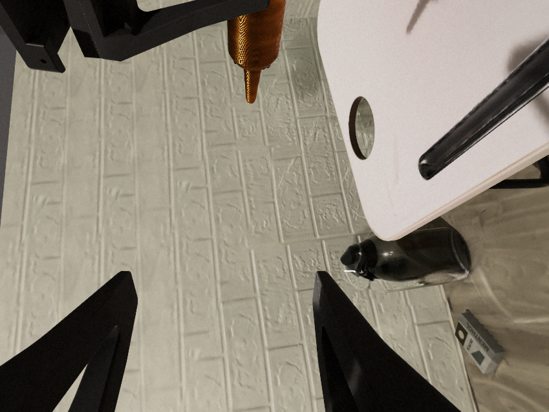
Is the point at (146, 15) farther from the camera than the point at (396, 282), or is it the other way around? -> point at (396, 282)
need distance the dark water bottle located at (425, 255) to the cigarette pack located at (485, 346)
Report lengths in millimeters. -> 183
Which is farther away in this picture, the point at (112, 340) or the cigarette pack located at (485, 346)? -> cigarette pack located at (485, 346)
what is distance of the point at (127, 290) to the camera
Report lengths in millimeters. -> 102
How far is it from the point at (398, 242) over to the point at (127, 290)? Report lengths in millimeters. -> 659
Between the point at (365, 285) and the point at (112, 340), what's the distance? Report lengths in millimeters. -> 644
